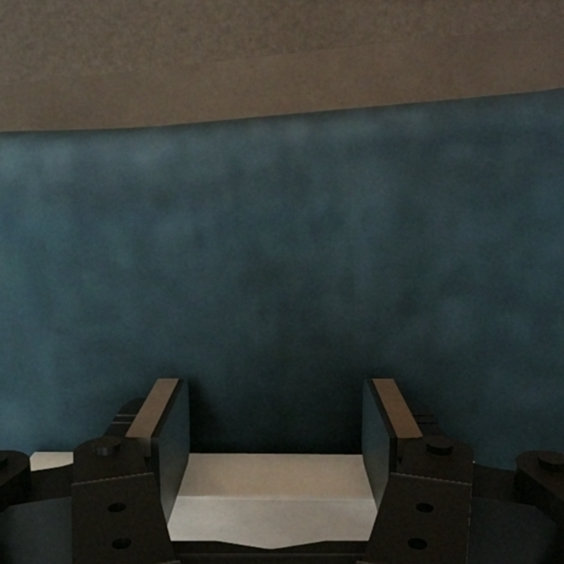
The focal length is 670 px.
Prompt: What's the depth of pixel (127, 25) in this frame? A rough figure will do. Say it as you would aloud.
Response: Eighty-six centimetres

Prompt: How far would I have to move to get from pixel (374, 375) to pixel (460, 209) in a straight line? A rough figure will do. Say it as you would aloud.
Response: Five centimetres

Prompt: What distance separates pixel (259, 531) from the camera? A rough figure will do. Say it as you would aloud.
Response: Fifteen centimetres

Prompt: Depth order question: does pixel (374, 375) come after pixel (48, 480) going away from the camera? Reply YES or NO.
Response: YES

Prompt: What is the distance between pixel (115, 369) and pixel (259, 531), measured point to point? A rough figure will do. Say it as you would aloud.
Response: Five centimetres

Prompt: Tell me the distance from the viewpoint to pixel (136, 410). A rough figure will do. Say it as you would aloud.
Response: Fifteen centimetres

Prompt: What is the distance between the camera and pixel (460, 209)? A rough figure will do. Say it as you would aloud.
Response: Sixteen centimetres

